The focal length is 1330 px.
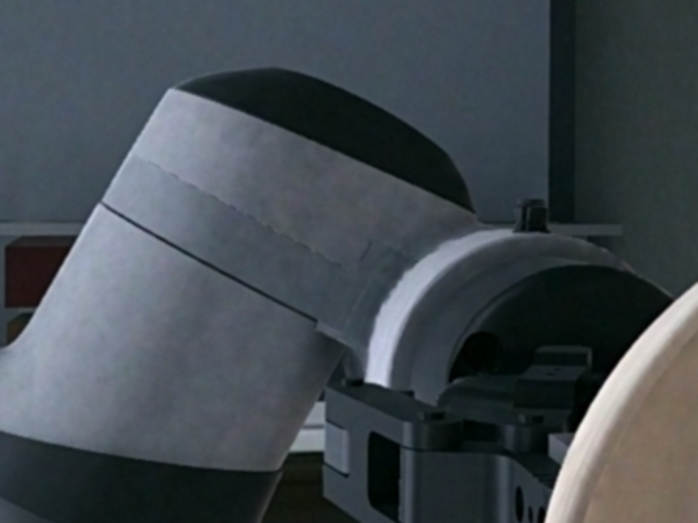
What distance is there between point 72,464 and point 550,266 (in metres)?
0.166

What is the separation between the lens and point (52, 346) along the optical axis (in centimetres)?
42.9

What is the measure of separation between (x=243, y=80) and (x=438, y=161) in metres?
0.069

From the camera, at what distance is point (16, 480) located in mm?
418

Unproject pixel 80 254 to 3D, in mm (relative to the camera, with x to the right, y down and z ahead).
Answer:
(-85, -3, 439)

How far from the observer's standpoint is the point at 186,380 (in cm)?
41.7

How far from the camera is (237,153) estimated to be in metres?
0.418

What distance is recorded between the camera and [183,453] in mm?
419

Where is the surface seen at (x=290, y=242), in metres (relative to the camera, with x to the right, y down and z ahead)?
(-0.018, -0.006, 0.419)

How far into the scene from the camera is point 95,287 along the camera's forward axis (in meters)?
0.426

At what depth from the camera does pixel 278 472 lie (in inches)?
17.79

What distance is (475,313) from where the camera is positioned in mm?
330

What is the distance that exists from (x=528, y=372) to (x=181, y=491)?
0.173 metres

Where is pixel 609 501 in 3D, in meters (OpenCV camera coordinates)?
(0.038, 0.035, 0.193)

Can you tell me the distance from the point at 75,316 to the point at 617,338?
18.0cm

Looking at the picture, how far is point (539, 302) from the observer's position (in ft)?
1.069
